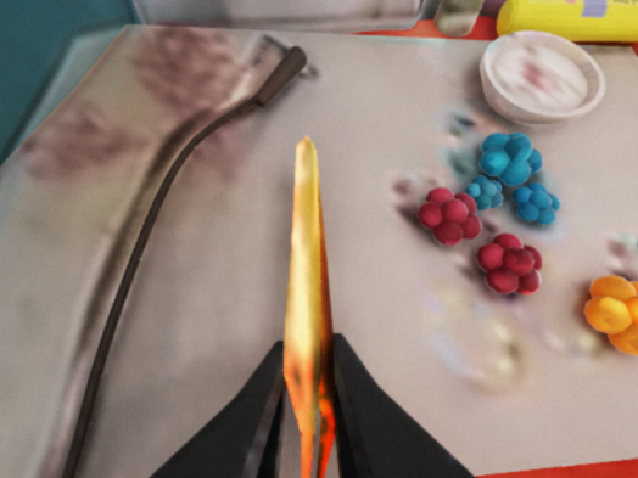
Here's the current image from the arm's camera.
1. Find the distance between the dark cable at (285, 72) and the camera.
roughly 173 millimetres
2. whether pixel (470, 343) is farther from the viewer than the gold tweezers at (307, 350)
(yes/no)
yes
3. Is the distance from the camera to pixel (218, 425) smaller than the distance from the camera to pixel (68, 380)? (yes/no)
yes
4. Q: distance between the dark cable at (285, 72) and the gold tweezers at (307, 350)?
roughly 145 millimetres
